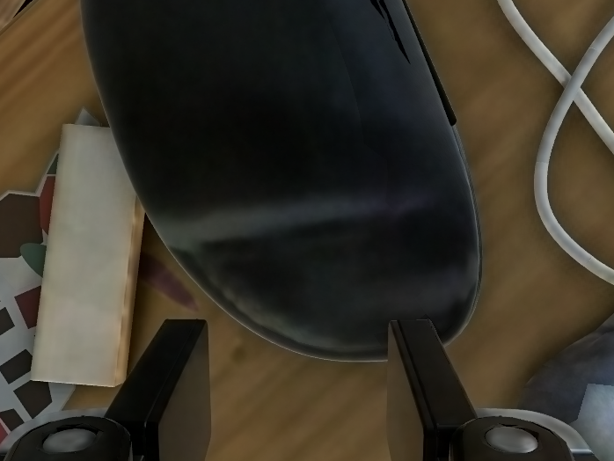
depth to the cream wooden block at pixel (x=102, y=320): 19.6 centimeters
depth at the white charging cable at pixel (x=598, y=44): 19.8 centimeters
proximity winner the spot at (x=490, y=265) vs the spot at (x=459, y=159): the spot at (x=459, y=159)
